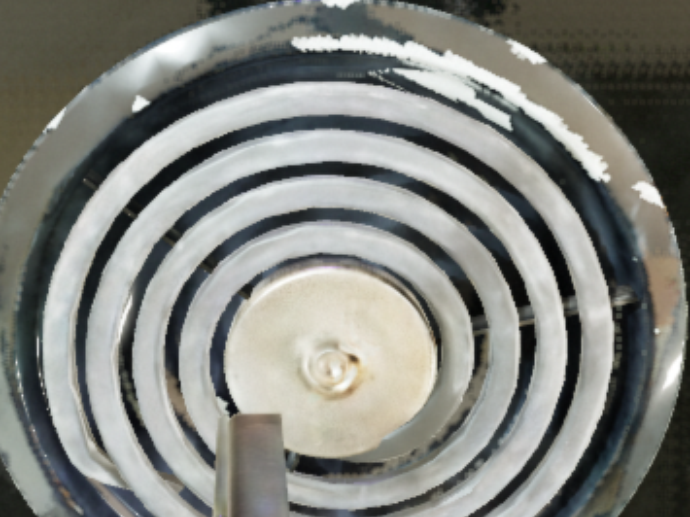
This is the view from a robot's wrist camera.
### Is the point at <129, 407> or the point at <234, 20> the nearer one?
The point at <234, 20>, it seems.

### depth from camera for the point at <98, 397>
I'd estimate 0.361 metres.

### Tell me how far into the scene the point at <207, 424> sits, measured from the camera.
That's 0.364 metres.

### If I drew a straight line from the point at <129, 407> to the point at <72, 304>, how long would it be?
Somewhere around 0.056 metres.

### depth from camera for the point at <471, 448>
0.366 metres.

